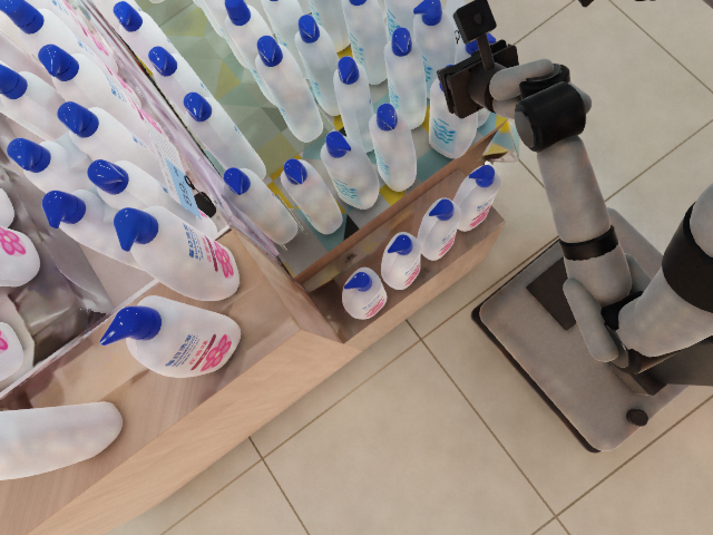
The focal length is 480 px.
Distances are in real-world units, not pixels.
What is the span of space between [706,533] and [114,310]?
5.054 feet

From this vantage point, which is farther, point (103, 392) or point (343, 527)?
point (343, 527)

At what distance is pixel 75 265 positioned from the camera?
75.8 cm

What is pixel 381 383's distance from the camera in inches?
57.07

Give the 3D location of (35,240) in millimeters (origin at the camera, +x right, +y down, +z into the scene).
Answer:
(-488, -41, 724)

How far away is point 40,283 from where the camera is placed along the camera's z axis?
70.7cm

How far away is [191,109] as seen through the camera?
2.397 ft

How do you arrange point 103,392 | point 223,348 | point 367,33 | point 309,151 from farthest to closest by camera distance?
point 309,151 > point 367,33 > point 103,392 > point 223,348

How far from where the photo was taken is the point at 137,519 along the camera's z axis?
4.785 ft

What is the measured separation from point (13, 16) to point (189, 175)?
1.012 ft

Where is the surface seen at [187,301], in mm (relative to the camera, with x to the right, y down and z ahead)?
(-260, 52, 734)

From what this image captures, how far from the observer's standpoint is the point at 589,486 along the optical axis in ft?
4.326

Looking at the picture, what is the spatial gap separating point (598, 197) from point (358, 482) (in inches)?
44.75

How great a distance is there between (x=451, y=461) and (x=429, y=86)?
1.023 meters

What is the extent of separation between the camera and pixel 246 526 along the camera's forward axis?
1.413m

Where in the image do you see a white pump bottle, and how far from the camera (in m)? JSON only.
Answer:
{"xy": [245, 183], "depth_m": 0.760}

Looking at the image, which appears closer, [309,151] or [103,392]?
[103,392]

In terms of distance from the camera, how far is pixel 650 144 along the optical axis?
1498 mm
